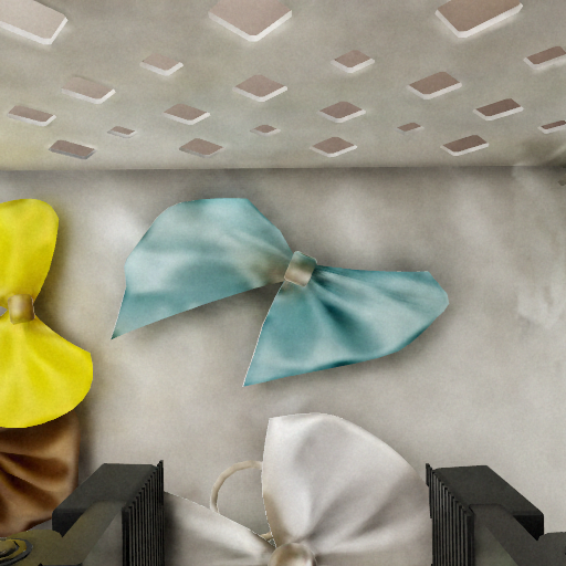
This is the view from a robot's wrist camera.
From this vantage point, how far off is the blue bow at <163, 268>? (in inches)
3.9

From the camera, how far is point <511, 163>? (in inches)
4.0

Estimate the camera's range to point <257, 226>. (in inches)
3.9

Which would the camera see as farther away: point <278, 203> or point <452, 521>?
point <278, 203>

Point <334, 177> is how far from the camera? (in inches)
4.1

